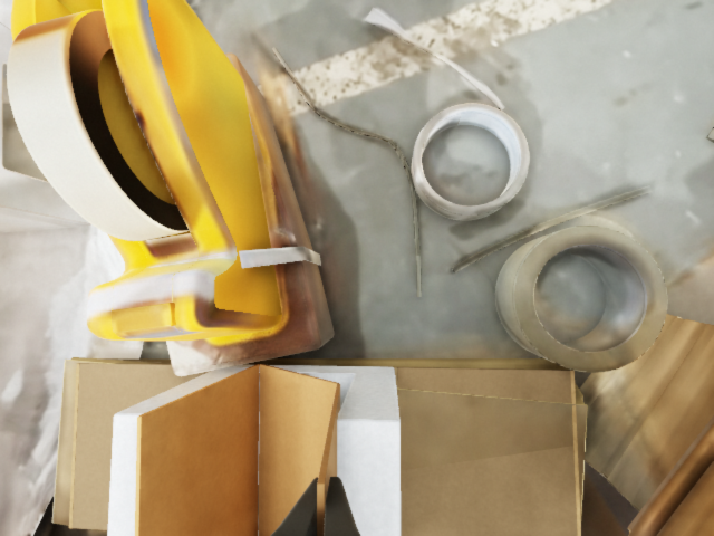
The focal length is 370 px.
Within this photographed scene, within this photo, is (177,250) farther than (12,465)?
No

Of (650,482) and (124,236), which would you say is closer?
(124,236)

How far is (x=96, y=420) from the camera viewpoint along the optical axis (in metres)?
0.296

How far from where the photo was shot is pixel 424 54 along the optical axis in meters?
0.331

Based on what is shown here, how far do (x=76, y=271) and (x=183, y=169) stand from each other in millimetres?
224

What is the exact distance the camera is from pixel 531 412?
0.268 meters

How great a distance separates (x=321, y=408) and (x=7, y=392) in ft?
1.013

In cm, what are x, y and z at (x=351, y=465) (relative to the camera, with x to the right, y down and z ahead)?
(-0.2, 8.3, 15.8)

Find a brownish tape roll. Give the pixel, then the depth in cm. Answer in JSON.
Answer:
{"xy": [617, 347], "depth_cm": 25.6}

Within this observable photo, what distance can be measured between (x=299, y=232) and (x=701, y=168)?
328 millimetres

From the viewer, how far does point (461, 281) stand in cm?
31.6

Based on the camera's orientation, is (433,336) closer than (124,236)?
No

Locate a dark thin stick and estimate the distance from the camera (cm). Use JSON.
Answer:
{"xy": [625, 198], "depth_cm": 30.4}

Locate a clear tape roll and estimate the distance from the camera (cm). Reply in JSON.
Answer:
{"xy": [488, 115], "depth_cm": 29.9}

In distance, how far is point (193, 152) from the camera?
0.597 feet

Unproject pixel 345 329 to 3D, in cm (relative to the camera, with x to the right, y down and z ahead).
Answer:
(-1.0, 5.3, 32.3)

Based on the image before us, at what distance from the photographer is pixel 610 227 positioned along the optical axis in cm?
30.7

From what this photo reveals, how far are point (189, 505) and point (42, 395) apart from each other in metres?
0.263

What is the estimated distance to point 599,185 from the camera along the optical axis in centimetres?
31.0

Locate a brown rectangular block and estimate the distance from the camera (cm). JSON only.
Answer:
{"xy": [302, 318], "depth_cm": 26.3}

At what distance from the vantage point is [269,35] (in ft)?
1.133
